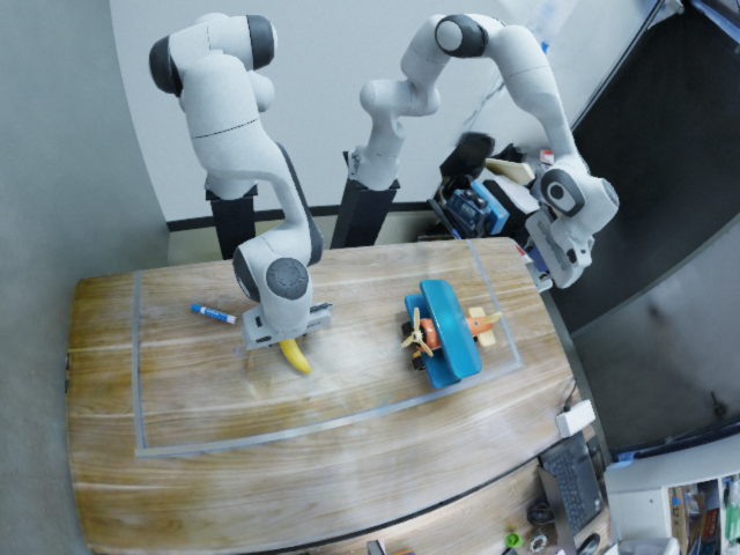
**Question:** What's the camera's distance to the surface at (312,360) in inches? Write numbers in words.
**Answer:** Thirty inches

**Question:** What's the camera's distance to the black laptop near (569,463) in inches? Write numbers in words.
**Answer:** Thirty inches

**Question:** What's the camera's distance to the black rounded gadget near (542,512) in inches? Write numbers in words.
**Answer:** Twenty-five inches

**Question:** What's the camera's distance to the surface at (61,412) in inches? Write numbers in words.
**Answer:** Nineteen inches

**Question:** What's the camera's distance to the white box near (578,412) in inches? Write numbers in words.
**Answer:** Thirty-one inches

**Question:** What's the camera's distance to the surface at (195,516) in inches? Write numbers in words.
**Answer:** Nineteen inches

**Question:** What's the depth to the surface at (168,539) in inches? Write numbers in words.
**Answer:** Seventeen inches

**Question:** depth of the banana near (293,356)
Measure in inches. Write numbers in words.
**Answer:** Twenty-eight inches

